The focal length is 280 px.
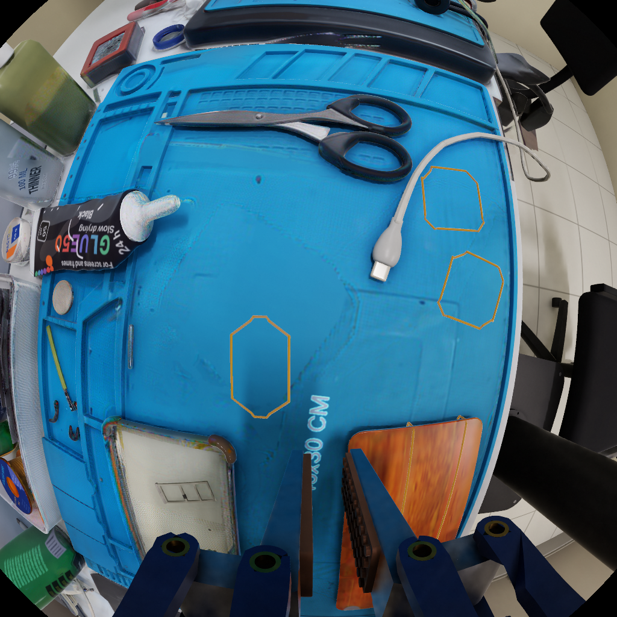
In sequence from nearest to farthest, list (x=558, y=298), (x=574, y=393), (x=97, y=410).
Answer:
1. (x=97, y=410)
2. (x=574, y=393)
3. (x=558, y=298)

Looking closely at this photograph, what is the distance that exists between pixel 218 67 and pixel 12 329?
229 mm

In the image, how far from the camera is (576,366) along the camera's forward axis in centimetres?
50.6

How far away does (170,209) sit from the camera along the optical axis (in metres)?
0.11

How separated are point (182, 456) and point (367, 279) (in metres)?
0.14

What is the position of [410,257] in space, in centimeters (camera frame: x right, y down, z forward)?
(5.2, -2.6, 13.5)

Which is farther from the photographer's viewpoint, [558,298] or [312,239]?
[558,298]

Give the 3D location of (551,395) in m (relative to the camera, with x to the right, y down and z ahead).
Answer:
(0.709, 0.254, 0.563)

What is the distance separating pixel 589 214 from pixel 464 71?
5.948ft

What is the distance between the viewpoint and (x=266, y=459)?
0.13 meters

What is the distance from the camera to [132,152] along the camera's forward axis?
5.47 inches

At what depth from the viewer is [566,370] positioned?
725 mm

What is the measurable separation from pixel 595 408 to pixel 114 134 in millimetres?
1088

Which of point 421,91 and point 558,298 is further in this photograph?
point 558,298

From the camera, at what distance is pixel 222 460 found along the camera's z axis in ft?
0.42

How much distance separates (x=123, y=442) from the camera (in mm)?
126

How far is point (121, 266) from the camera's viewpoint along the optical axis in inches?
5.34

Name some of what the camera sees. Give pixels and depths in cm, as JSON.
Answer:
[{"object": "blue ring", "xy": [166, 37], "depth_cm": 14.3}, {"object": "phone case", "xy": [184, 458], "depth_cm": 12.8}, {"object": "green liquid bottle", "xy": [56, 121], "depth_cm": 10.8}, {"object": "wood textured phone", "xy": [381, 446], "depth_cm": 12.1}, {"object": "scissors", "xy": [342, 111], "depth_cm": 13.2}, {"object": "black glue tube", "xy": [88, 245], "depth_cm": 11.8}]
